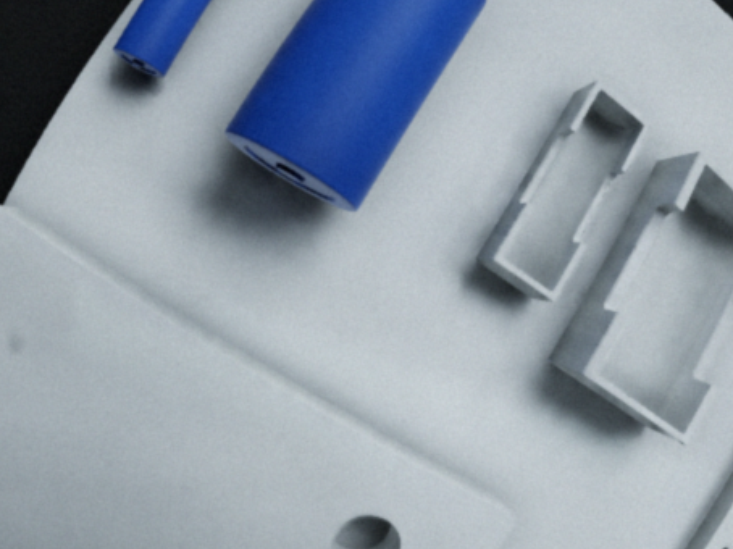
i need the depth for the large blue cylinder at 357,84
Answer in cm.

I'd estimate 10.8 centimetres.

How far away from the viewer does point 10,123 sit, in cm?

It's roughly 13.5 centimetres from the lens.

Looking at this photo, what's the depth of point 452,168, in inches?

I'd estimate 5.7 inches.

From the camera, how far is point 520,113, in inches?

About 5.7 inches.

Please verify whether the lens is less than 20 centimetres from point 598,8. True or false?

true

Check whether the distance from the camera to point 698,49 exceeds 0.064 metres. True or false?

true

